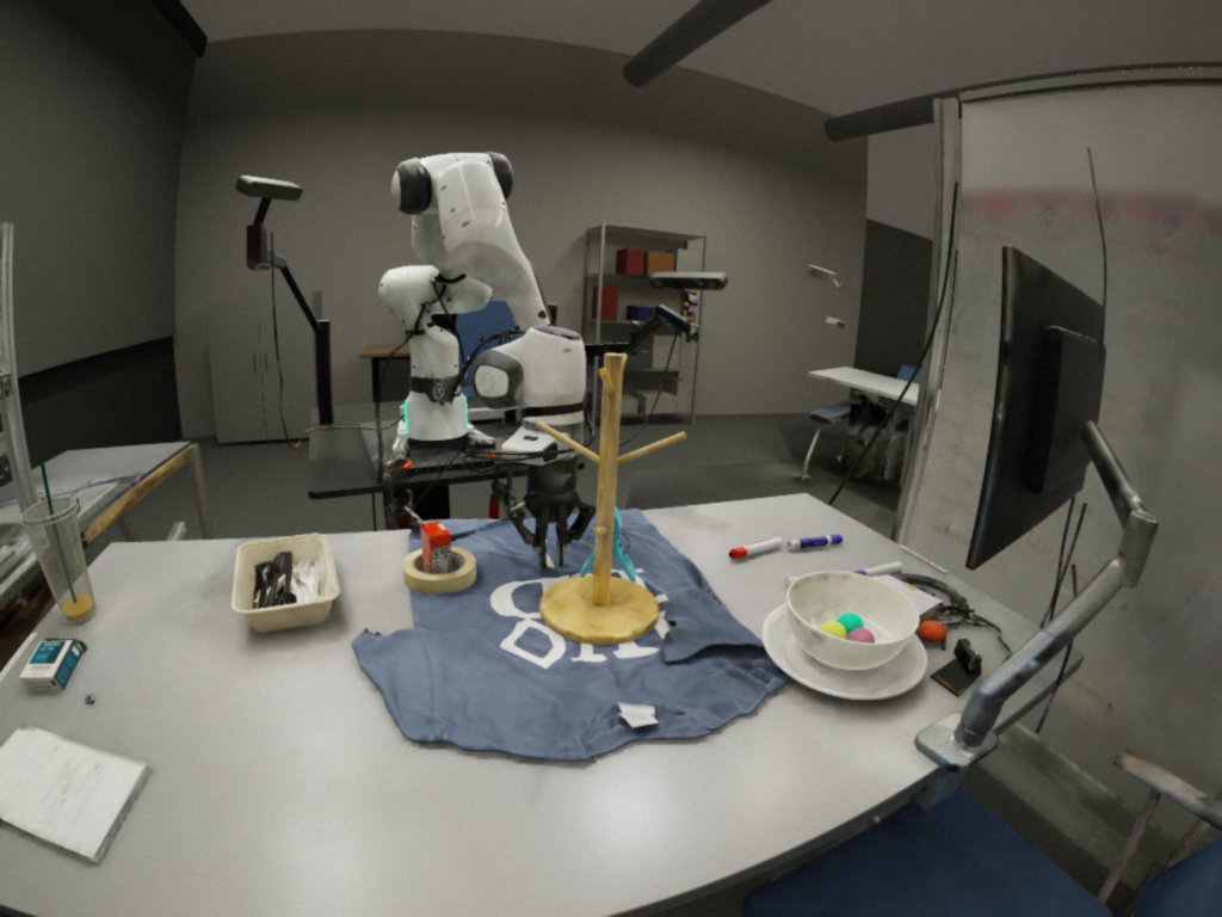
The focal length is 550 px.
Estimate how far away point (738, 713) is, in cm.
54.0
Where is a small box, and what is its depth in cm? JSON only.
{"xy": [43, 669], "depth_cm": 37.7}
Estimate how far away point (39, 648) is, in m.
0.403
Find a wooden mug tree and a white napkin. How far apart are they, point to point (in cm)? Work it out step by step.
Wooden mug tree: pixel (608, 599), depth ≈ 72.5 cm
White napkin: pixel (85, 775), depth ≈ 29.3 cm
Difference across the image ≈ 52.8 cm
Depth difference = 72.5 − 29.3 = 43.2 cm
Total distance = √(difference across the image² + depth difference²) = √(52.8² + 43.2²) = 68.2 cm
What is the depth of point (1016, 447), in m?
0.531
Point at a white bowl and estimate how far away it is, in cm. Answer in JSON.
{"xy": [847, 596], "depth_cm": 70.6}
